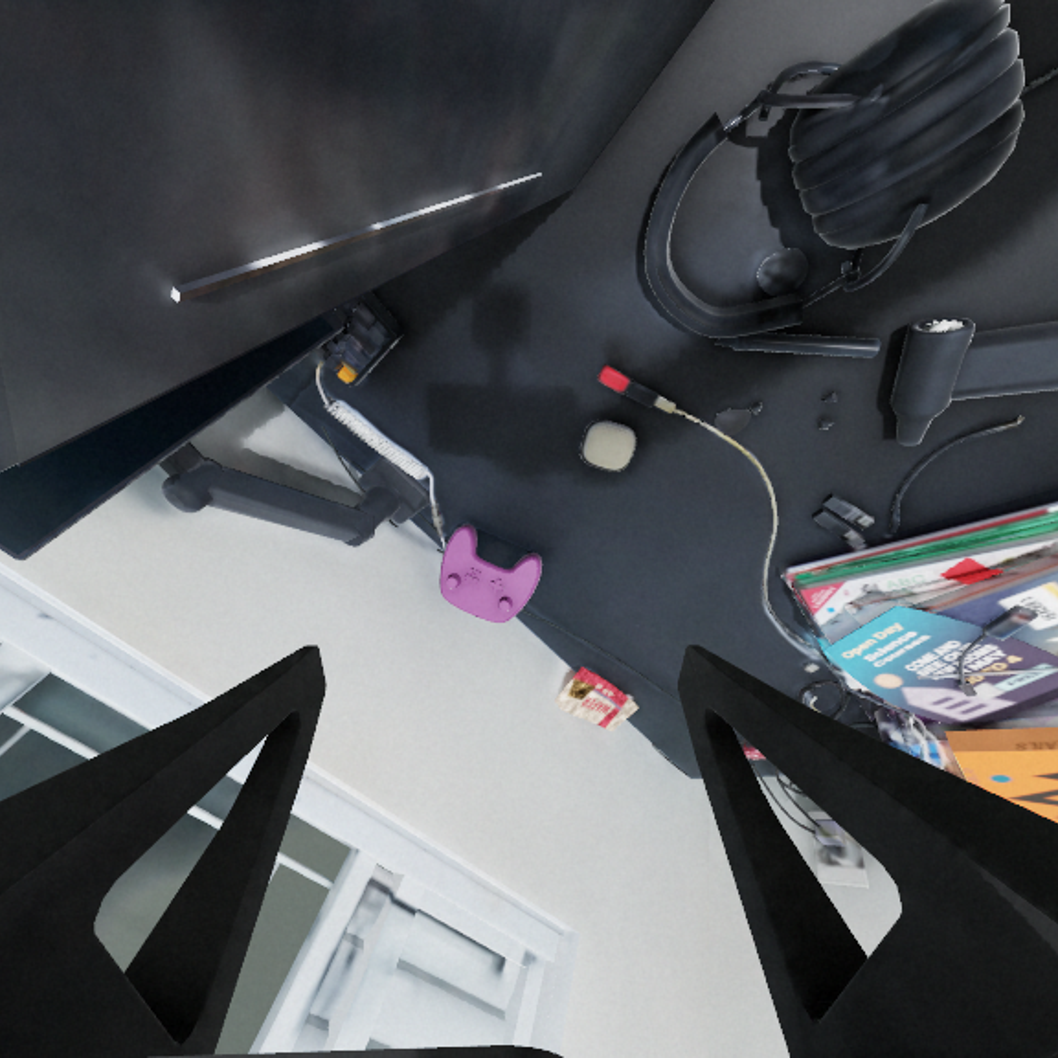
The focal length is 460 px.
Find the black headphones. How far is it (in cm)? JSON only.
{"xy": [891, 151], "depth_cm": 26.1}
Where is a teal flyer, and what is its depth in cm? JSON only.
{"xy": [888, 664], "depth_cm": 51.8}
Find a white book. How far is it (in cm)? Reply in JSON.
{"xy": [829, 592], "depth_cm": 51.8}
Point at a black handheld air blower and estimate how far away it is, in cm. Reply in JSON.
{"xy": [1005, 360], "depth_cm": 35.1}
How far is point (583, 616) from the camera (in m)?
0.752
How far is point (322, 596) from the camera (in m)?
0.597
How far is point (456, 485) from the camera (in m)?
0.654
